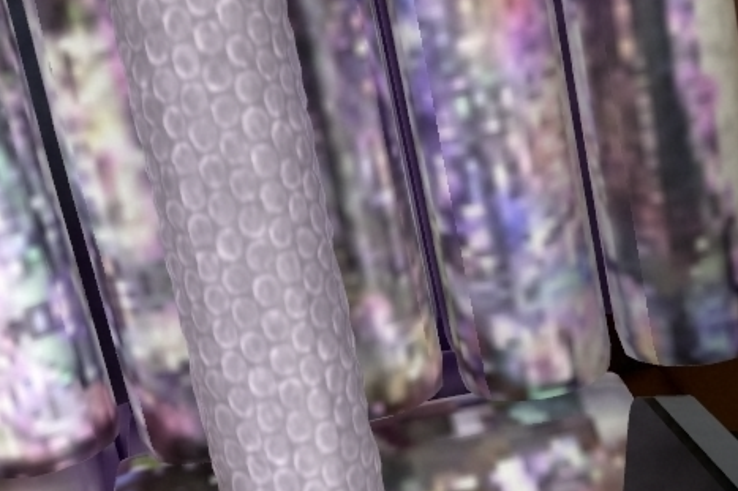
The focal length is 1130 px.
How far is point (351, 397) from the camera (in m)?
0.438
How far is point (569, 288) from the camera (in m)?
0.486
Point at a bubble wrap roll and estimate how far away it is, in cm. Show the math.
Position in the image: (258, 153)
Endpoints: (172, 284), (333, 247)
Size in pixels = √((333 − 172)² + (284 − 247)²) = 165 px
Physical size ≈ 6.3 cm
Distance from the camera = focal length × physical size ÷ size in pixels = 1130 × 6.3 ÷ 165 = 43.1 cm
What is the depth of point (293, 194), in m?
0.417
